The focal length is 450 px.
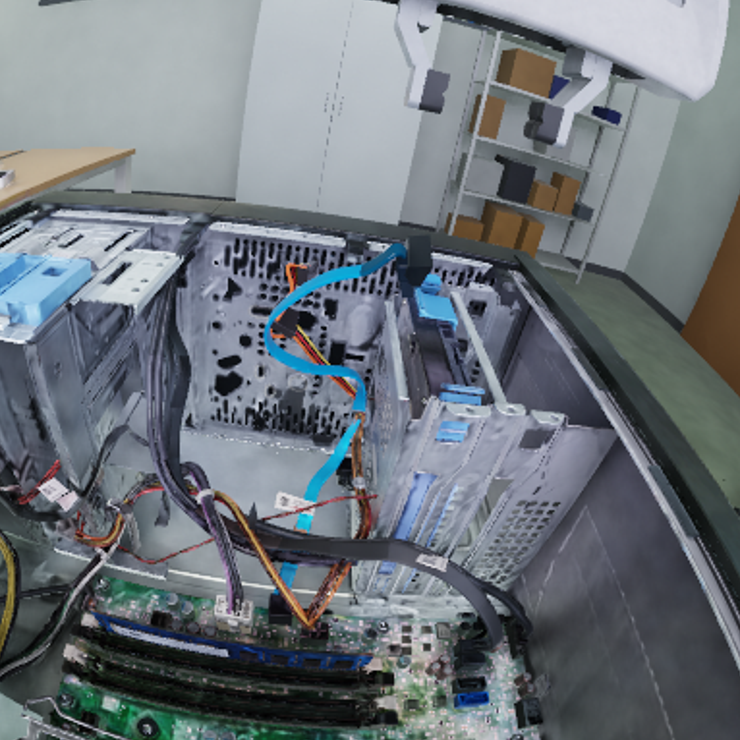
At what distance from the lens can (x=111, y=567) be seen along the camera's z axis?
221 millimetres

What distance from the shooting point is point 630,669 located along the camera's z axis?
13.5cm

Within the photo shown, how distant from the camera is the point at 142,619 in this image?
0.634 ft

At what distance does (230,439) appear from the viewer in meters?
0.336

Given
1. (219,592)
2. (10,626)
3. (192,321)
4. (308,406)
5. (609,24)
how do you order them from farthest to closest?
(308,406) → (192,321) → (219,592) → (10,626) → (609,24)

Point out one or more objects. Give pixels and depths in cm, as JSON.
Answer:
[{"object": "memory module", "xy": [126, 630], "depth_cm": 16.8}, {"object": "blue data cable", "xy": [412, 263], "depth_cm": 16.5}]

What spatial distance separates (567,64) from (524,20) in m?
0.040

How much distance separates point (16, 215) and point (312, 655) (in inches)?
12.21

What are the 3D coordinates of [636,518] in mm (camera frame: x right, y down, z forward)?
(111, 63, 159)

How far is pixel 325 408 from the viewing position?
0.333 meters

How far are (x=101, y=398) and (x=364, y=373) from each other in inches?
6.88

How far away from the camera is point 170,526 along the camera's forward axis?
0.848 feet

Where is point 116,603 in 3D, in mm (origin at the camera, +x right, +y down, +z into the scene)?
(-137, 128, 195)

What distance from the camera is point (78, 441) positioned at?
0.188 m

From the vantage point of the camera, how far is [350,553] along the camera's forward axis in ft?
0.632

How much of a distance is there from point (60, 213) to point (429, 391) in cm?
25.1

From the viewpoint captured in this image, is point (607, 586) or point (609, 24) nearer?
point (609, 24)

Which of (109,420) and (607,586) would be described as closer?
(607,586)
